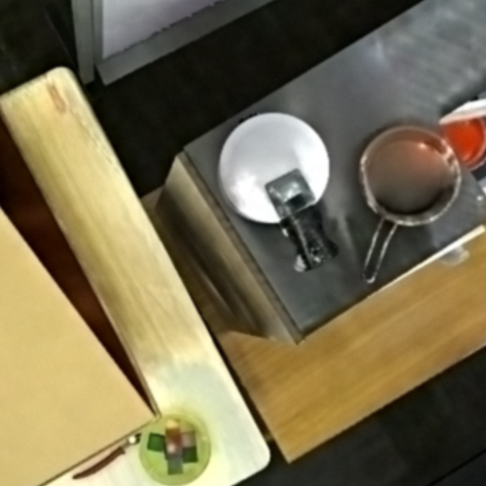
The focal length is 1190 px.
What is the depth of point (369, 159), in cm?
152.9
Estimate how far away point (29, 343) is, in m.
1.701
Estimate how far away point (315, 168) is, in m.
1.444
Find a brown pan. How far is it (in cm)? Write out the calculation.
Location: (404, 163)
Opposite edges: (369, 204), (454, 202)
Size in pixels = sqrt((454 - 369)^2 + (204 - 202)^2) = 85 px
Physical size ≈ 10.9 cm
Distance from the camera = focal length * physical size / size in pixels = 1190 * 10.9 / 85 = 152.6 cm
